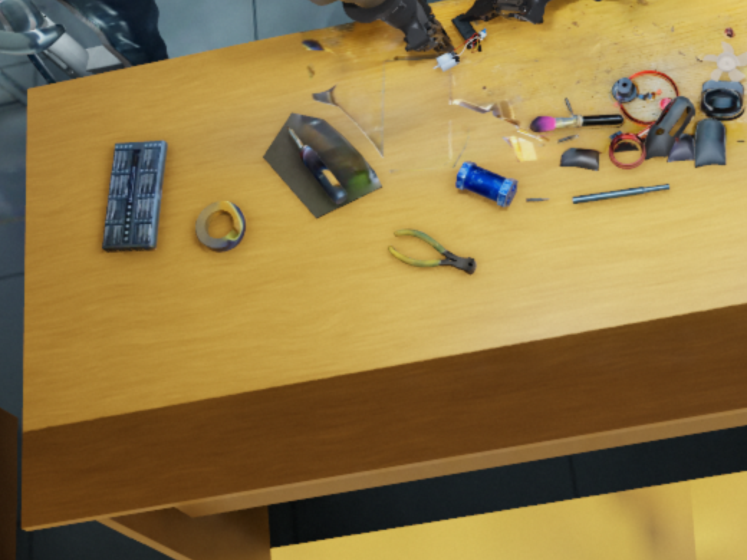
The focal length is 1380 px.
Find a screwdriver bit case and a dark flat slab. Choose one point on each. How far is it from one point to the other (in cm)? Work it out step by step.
Screwdriver bit case: pixel (124, 224), depth ≈ 175.8 cm
Dark flat slab: pixel (319, 134), depth ≈ 177.3 cm
Gap in the image plane ≈ 27.4 cm
Depth gap = 177.3 − 175.8 = 1.5 cm
Total distance = √(gap in the image plane² + depth gap²) = √(27.4² + 1.5²) = 27.4 cm
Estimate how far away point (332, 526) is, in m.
2.43
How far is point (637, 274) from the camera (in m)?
1.61
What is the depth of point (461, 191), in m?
1.70
